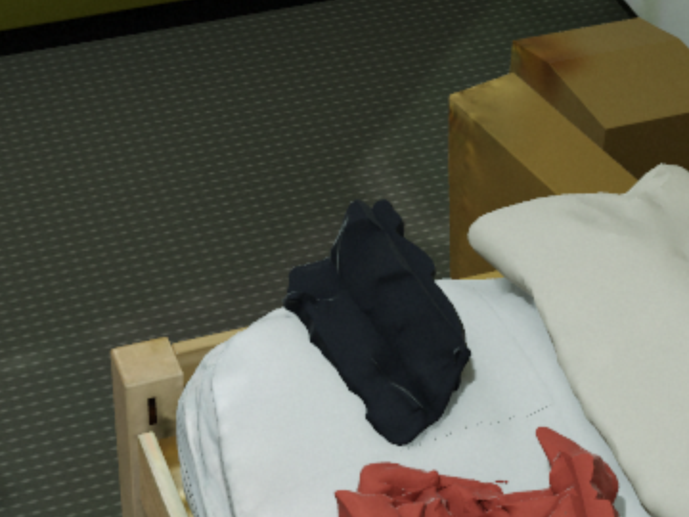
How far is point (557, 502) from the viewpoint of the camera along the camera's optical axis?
157.5 cm

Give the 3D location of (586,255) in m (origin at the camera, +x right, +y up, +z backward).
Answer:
(0.240, 0.003, -1.870)

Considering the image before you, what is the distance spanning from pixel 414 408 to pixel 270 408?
5.60 inches

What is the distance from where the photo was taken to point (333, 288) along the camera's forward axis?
1890 millimetres

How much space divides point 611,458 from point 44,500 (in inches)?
67.36

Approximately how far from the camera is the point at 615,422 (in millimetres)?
1742

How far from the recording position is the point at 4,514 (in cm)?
323.7

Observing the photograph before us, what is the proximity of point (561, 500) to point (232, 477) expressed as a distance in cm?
34.7

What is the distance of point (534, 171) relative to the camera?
9.414 ft

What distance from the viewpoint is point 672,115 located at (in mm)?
3063

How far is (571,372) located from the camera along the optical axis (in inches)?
70.83

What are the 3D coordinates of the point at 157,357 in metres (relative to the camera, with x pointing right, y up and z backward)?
(-0.203, -0.108, -2.077)

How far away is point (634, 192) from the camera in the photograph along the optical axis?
198.6 cm

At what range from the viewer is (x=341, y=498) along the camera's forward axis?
5.265ft

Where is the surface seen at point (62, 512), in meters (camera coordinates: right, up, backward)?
(-0.481, -0.432, -3.244)

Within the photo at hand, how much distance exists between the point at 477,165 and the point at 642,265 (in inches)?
45.85

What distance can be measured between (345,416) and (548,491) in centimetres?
24.1
